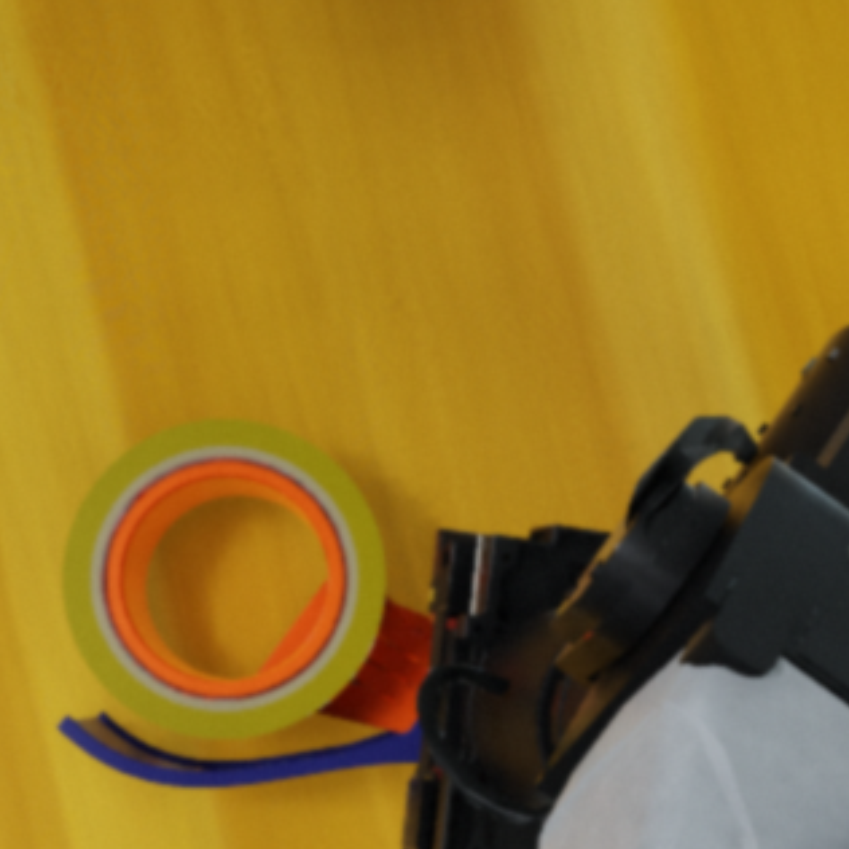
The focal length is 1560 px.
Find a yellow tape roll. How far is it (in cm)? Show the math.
Location: (106, 501)
Edges: (62, 578), (386, 578)
Apparent size = 386 - 62 = 324 px
Actual size ~ 9.9 cm
Depth = focal length * actual size / apparent size = 1560 * 9.9 / 324 = 47.7 cm
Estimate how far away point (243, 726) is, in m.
0.477
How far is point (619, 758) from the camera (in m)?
0.237
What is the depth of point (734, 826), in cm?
21.3
